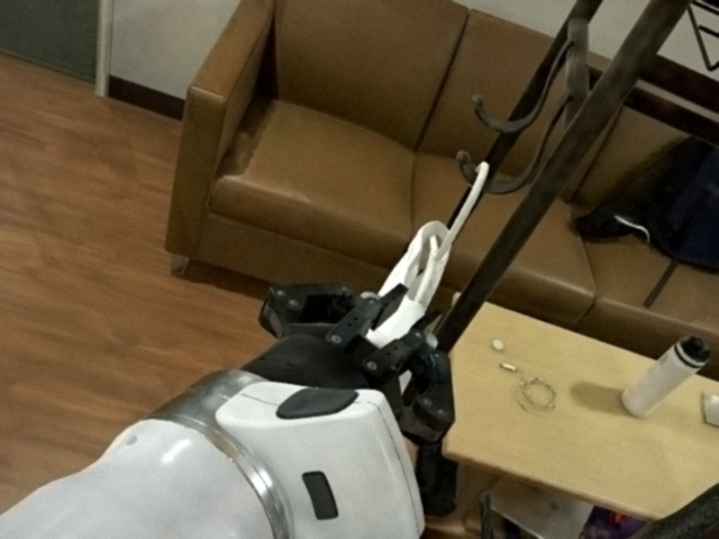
Q1. Which object lies further away from the lens, the white water bottle at x=663, y=371 or the clothes rack at x=608, y=93?
A1. white water bottle

Q2. Estimate the distance between the camera and the spot at pixel x=609, y=216. Answer in meters. Number only.
A2. 2.16

Q3. Is the spot at pixel x=692, y=215 less than 5 m away from where the picture was taken?
A3. yep

Q4. Camera-to-spot at pixel x=472, y=259 range? Answer in meters. Number only.
A4. 1.92

Q5. depth of the spot at pixel x=182, y=309
Answer in meters. Number only.
A5. 2.05

Q6. Which is closest to the camera between the spot at pixel x=592, y=231 and the spot at pixel x=153, y=378?
A6. spot at pixel x=153, y=378

Q7. From this vantage point, how far off is the spot at pixel x=124, y=208? Answer in meters. Number only.
A7. 2.26

